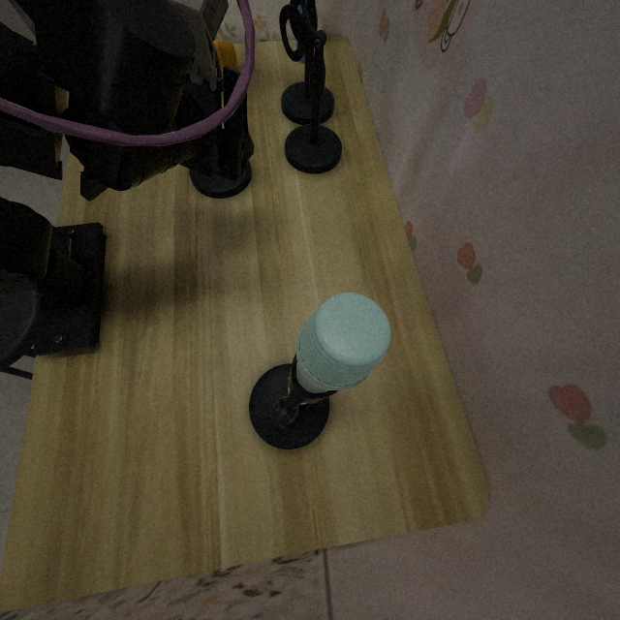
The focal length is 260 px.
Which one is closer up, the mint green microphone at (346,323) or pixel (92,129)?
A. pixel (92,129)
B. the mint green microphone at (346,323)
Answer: B
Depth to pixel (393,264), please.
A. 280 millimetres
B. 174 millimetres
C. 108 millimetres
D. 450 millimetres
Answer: D
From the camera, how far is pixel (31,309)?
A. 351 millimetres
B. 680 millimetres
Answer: B
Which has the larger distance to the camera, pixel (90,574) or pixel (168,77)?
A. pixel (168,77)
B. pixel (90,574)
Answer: B
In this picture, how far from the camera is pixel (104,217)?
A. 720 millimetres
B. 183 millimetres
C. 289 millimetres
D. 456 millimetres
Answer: D
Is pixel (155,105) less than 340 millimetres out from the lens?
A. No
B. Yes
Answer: B
